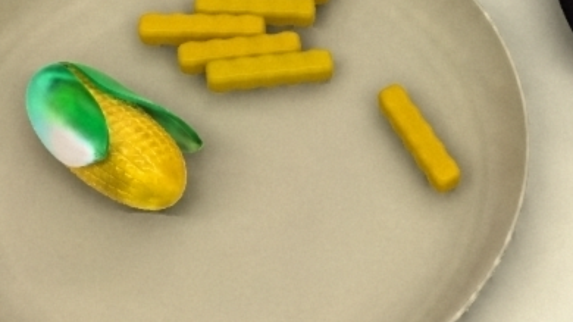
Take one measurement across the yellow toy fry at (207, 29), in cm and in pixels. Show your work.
Actual size: about 5.5 cm
Edge pixels: (138, 29), (265, 29)
Size in the image = 265 - 138 = 127 px
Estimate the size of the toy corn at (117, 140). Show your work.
Actual size: about 7.6 cm
Edge pixels: (28, 88), (186, 182)
Size in the image = sqrt((186 - 28)^2 + (182 - 88)^2) = 184 px
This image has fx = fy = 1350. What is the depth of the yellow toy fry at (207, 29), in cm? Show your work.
Depth = focal length * actual size / size in the image = 1350 * 5.5 / 127 = 58.5 cm
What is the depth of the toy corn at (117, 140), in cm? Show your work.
Depth = focal length * actual size / size in the image = 1350 * 7.6 / 184 = 55.8 cm
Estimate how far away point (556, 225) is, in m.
0.567
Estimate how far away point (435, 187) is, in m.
0.562
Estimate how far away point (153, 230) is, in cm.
54.5
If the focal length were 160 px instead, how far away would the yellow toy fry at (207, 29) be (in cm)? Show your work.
Depth = focal length * actual size / size in the image = 160 * 5.5 / 127 = 6.9 cm
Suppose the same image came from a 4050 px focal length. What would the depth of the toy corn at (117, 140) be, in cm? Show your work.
Depth = focal length * actual size / size in the image = 4050 * 7.6 / 184 = 167.3 cm
